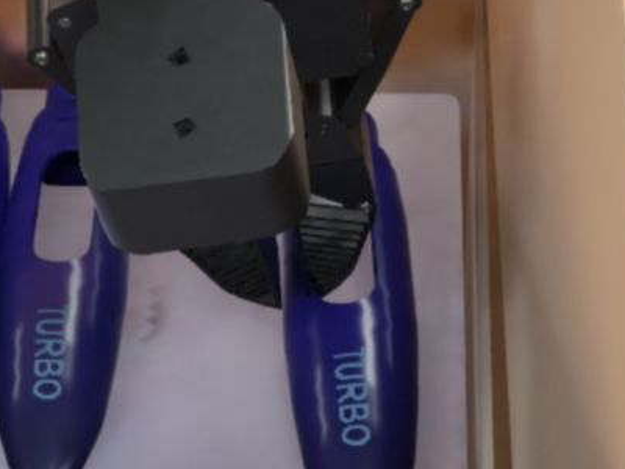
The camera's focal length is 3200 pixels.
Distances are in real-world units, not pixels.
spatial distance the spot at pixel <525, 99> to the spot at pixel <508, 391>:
74 mm.
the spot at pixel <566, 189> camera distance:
715 mm.
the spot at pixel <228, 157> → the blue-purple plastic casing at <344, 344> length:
204 mm.
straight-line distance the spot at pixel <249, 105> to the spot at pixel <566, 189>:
73 mm.
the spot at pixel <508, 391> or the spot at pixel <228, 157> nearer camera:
The spot at pixel <228, 157>.
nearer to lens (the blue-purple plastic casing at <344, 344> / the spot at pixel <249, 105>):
The spot at pixel <249, 105>.
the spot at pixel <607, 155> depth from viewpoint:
650 mm.
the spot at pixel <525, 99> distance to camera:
810 mm.
